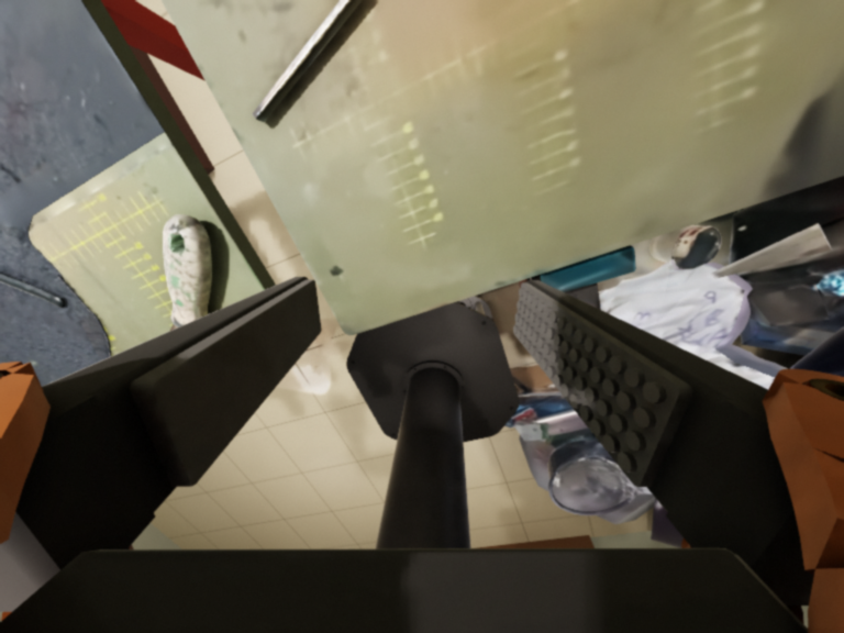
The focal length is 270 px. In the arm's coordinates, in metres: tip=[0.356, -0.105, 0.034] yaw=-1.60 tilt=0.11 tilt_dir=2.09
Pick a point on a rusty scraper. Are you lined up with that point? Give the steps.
Rusty scraper: pixel (184, 254)
Where the gripper would land: (431, 250)
Error right in the picture ≈ -0.185 m
Error up in the picture ≈ -0.005 m
Picture right, in the arm's axes = (cos(yaw), sin(yaw)) = (cos(-1.60), sin(-1.60)) = (-0.029, -1.000)
Picture up, in the arm's axes = (-sin(yaw), cos(yaw)) = (1.000, -0.029)
Move = error right × picture right + error up × picture up = -0.185 × (-0.029, -1.000) + (-0.005) × (1.000, -0.029) = (0.000, 0.185) m
Target = tip + move = (0.356, -0.105) + (0.000, 0.185) = (0.356, 0.080) m
Length of the move = √(0.000² + 0.185²) = 0.185 m
Lined up (within 0.02 m)? 0.185 ≥ 0.02, so no
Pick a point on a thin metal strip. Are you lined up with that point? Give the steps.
Thin metal strip: pixel (317, 46)
Where the gripper would land: (431, 250)
Error right in the picture ≈ -0.071 m
Error up in the picture ≈ 0.117 m
Picture right, in the arm's axes = (cos(yaw), sin(yaw)) = (cos(-1.60), sin(-1.60)) = (-0.029, -1.000)
Picture up, in the arm's axes = (-sin(yaw), cos(yaw)) = (1.000, -0.029)
Move = error right × picture right + error up × picture up = -0.071 × (-0.029, -1.000) + 0.117 × (1.000, -0.029) = (0.119, 0.068) m
Target = tip + move = (0.356, -0.105) + (0.119, 0.068) = (0.475, -0.037) m
Length of the move = √(0.119² + 0.068²) = 0.137 m
Lined up (within 0.02 m)? 0.137 ≥ 0.02, so no
